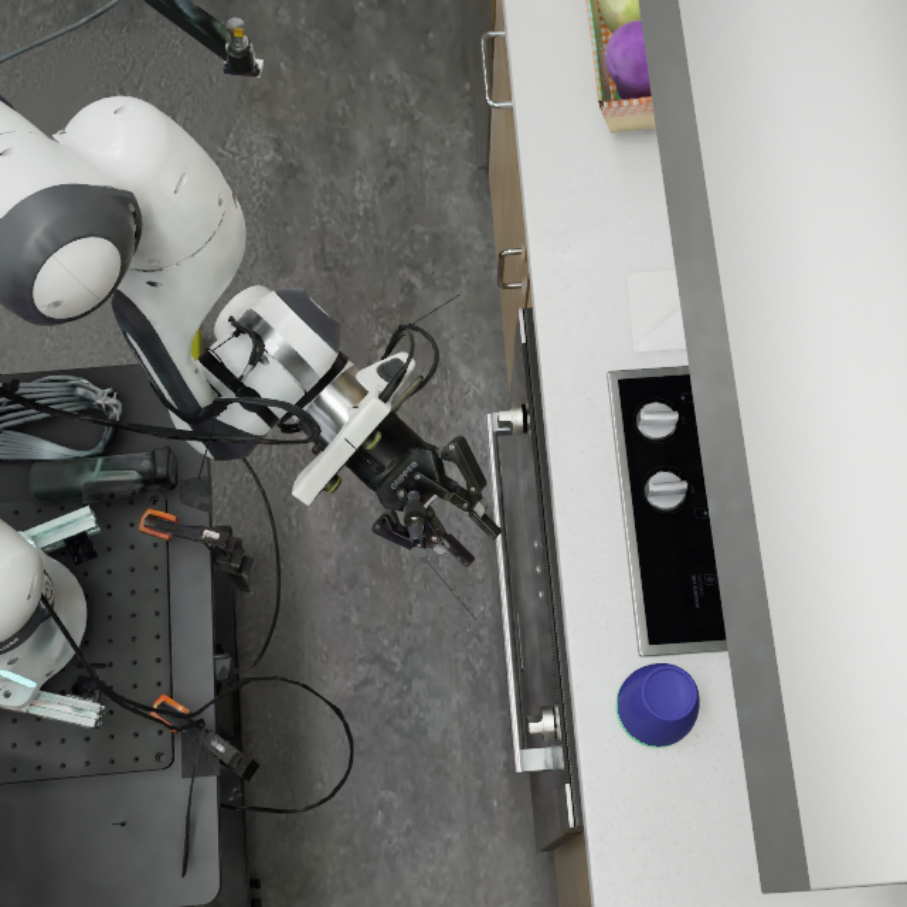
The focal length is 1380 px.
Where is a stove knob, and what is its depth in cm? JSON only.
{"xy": [663, 420], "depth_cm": 140.6}
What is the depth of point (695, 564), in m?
1.376
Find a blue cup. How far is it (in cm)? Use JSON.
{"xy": [661, 697], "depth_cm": 125.3}
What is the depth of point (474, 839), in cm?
214.3
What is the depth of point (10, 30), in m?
2.612
